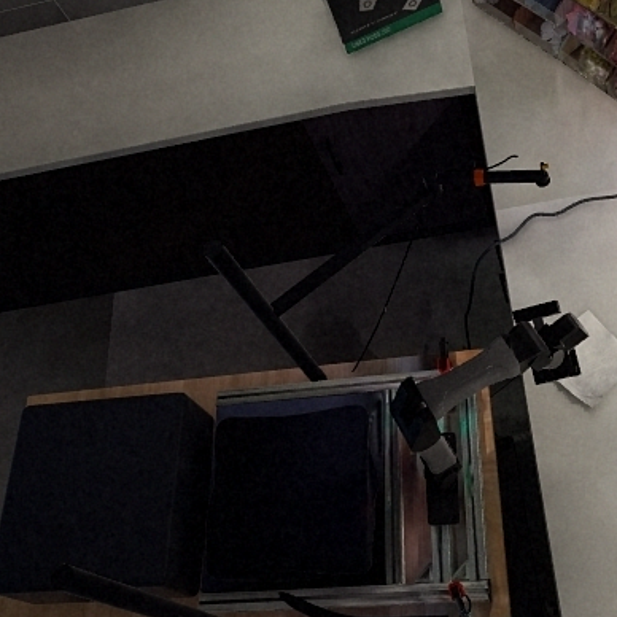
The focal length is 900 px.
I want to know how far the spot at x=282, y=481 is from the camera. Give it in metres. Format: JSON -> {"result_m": 1.99}
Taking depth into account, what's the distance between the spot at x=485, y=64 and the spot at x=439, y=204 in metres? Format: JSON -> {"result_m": 0.66}
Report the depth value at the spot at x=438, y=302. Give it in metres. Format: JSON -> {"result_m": 3.08}
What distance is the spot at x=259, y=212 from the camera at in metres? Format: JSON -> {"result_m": 2.97}
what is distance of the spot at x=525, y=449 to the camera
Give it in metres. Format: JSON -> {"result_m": 2.78}
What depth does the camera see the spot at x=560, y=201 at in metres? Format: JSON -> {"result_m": 2.14}
